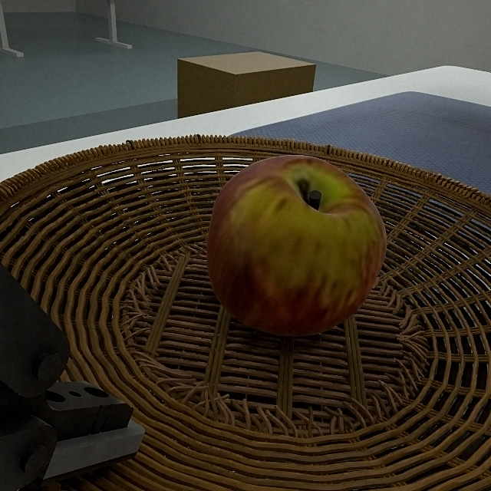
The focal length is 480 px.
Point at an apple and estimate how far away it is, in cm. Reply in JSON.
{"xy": [325, 235], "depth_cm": 17.3}
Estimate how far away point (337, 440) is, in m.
0.172
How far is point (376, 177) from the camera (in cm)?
31.7
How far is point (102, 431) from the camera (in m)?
0.115
